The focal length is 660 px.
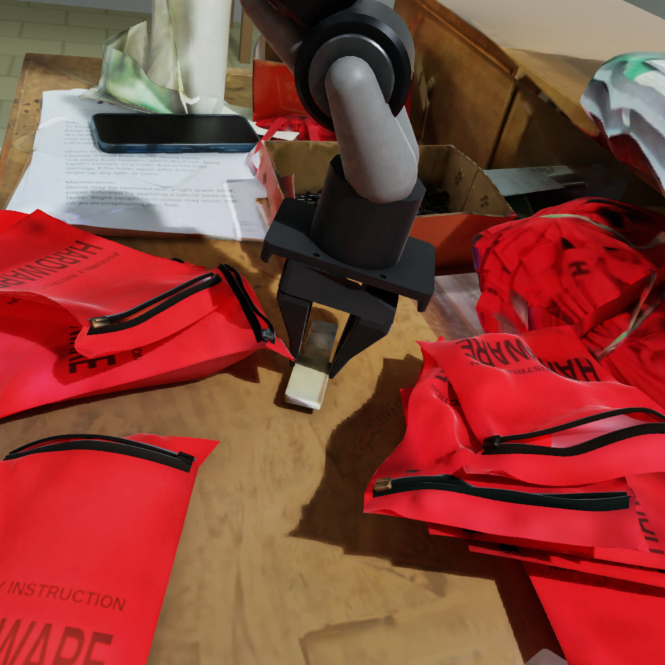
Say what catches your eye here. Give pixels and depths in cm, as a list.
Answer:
- red pouch [70, 257]: 47.0 cm
- black phone [110, 129]: 68.6 cm

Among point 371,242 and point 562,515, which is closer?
point 562,515

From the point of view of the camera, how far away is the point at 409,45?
33.1 cm

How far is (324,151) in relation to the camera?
24.81 inches

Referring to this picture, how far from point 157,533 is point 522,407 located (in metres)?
0.20

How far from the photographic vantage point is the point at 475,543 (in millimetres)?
317

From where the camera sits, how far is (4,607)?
28.0cm

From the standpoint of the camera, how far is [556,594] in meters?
0.34

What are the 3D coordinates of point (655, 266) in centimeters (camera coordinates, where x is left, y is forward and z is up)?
(-24.2, 49.8, 4.9)

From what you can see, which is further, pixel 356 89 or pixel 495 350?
pixel 495 350

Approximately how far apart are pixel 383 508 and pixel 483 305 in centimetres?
24.6

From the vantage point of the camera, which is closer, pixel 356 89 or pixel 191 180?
pixel 356 89

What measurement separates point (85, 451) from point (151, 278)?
148 millimetres

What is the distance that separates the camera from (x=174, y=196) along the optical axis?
619mm

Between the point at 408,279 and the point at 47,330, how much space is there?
23.6 centimetres

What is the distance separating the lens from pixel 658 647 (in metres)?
0.33

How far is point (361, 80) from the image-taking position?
0.31m

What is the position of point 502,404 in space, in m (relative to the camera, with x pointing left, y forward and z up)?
(-0.093, 0.364, -0.039)
